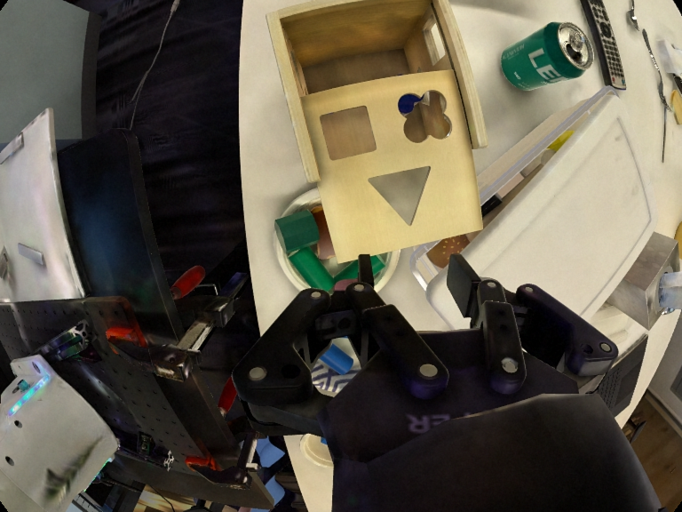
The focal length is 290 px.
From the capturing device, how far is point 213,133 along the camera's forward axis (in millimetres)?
994

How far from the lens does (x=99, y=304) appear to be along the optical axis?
21.3cm

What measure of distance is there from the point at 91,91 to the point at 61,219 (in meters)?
1.368

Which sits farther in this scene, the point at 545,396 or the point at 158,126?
the point at 158,126

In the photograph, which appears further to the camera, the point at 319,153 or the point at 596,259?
the point at 596,259

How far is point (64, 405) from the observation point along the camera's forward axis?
0.589 ft

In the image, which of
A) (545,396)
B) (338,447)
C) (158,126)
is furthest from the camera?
(158,126)

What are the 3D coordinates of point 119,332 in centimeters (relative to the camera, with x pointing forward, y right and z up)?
(21.1, -21.0, -7.3)

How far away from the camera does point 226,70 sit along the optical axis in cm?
91.1

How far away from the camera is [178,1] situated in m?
0.772

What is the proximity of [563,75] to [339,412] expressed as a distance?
0.348 m

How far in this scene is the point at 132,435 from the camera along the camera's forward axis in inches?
11.24

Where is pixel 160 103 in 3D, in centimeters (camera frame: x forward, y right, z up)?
(93.9, -76.5, 64.4)

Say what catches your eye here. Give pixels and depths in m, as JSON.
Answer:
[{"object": "wooden shape sorter box", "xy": [354, 72], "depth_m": 0.280}, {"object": "green cylinder", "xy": [311, 263], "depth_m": 0.336}, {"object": "green soda can", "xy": [558, 56], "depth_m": 0.179}, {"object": "black remote control", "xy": [617, 79], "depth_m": 0.247}]

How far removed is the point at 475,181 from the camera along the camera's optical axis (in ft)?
0.678

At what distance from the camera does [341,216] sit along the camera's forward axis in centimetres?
21.6

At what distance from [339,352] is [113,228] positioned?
313mm

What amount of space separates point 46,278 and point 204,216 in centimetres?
94.0
